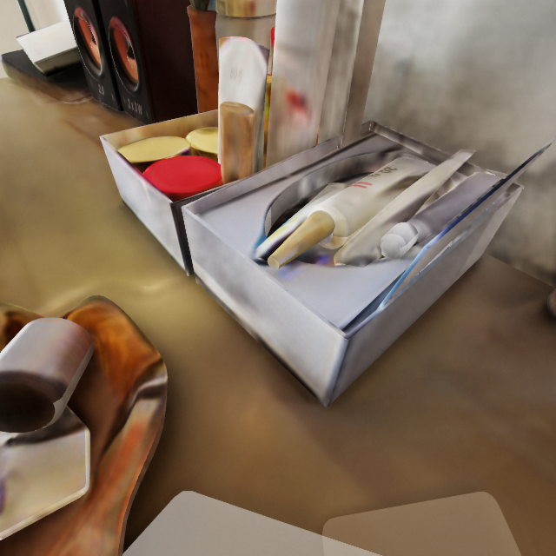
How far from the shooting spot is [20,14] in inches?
40.43

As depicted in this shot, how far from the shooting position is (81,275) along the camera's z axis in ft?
0.751

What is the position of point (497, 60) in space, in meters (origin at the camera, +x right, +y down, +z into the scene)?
(0.152, -0.151, 0.218)

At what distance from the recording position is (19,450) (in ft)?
0.430

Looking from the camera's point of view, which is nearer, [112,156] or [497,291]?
[497,291]

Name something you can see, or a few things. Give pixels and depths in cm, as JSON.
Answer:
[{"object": "cream tube", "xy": [427, 185], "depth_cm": 19.4}, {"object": "long squeeze tube", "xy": [334, 211], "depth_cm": 16.9}, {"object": "maroon speaker", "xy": [89, 46], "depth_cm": 46.2}]

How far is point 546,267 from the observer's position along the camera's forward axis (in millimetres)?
252

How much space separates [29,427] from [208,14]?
0.377m

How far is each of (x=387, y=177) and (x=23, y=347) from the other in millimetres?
217

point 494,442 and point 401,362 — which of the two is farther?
point 401,362

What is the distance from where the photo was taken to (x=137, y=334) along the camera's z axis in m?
0.163

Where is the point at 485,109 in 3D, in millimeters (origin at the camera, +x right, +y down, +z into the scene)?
(155, -127, 235)

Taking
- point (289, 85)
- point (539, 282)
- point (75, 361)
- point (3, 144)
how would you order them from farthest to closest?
point (3, 144)
point (539, 282)
point (289, 85)
point (75, 361)

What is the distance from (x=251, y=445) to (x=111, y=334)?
3.54 inches

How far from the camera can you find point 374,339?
0.501 ft

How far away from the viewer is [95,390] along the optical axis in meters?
0.155

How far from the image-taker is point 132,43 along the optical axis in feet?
1.204

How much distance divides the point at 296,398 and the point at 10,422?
0.408 feet
